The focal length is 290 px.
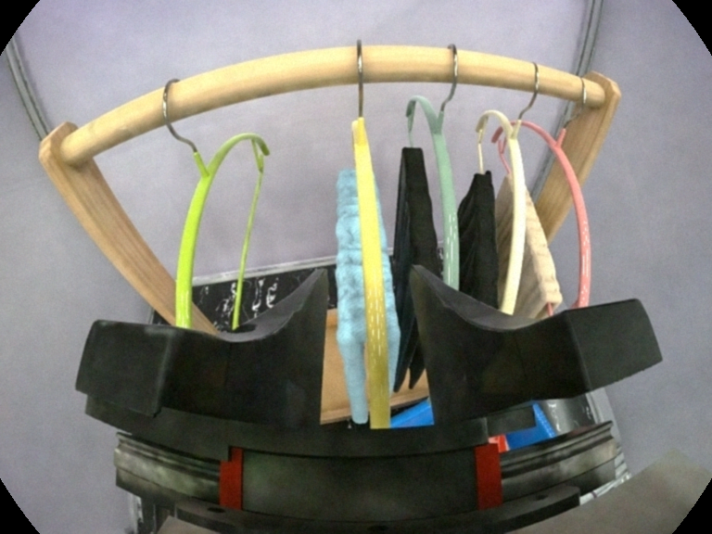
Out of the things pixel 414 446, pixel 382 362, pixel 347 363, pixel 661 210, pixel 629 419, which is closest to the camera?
pixel 414 446

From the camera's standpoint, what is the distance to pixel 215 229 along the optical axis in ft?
2.179

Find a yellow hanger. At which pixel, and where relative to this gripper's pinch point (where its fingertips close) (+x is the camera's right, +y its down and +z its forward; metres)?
(377, 301), offset (0.005, 0.020, 0.012)

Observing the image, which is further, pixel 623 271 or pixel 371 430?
pixel 623 271

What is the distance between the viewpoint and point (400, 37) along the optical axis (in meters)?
0.392

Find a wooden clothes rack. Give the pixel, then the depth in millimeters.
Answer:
(147, 272), 256 millimeters

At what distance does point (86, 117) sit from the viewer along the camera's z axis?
1.105ft

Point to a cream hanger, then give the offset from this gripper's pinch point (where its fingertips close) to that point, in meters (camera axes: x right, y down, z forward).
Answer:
[513, 273], offset (0.118, 0.006, 0.061)

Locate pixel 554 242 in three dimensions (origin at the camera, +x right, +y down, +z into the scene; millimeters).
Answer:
(592, -73, 705)

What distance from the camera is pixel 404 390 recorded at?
0.554 m

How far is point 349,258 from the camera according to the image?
10.28 inches

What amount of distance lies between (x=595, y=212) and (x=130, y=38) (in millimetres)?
1057

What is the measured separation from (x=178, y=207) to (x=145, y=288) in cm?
42.2

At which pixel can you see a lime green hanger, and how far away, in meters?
[186,310], 0.155 meters

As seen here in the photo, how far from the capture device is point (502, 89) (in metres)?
0.489

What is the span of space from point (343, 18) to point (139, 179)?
0.537 meters

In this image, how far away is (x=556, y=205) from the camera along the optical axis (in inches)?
12.00

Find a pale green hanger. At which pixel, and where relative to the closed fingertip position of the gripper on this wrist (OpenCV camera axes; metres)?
[453,281], offset (0.063, 0.012, 0.054)

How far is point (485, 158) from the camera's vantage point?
64.1 centimetres

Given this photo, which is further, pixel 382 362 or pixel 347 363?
pixel 347 363

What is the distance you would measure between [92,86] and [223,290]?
61.2cm

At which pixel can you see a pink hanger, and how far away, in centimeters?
[579, 203], 20.1 centimeters

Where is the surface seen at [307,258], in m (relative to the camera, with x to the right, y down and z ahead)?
(-0.141, -0.026, 0.820)
